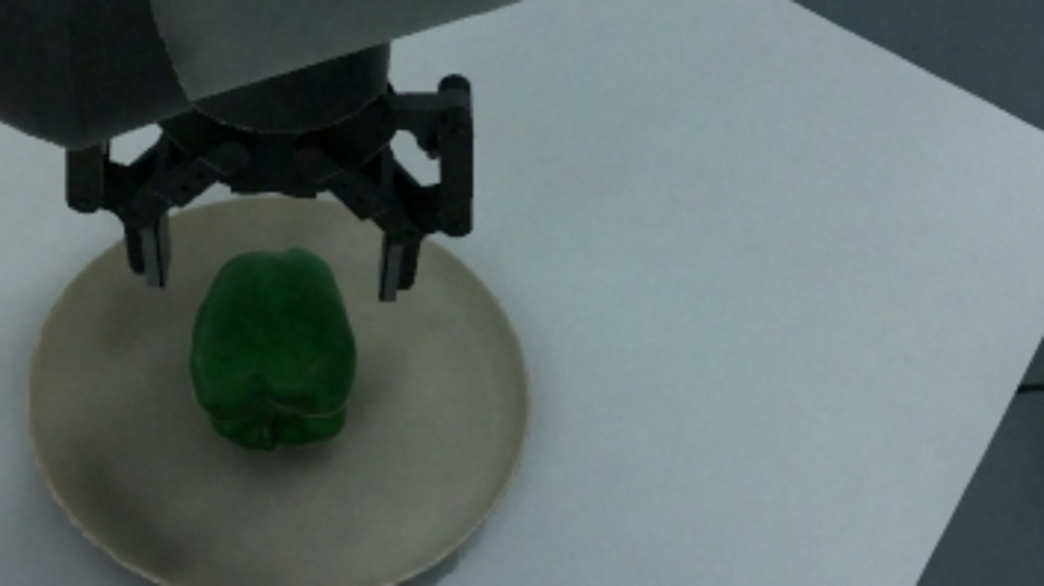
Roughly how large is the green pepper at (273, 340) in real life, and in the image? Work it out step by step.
True size ≈ 9.0 cm
Edge pixels: (273, 252), (273, 449)
Size in the image = 449 - 252 = 197 px
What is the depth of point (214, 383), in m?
0.482
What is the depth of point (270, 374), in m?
0.484
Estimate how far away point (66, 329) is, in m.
0.540
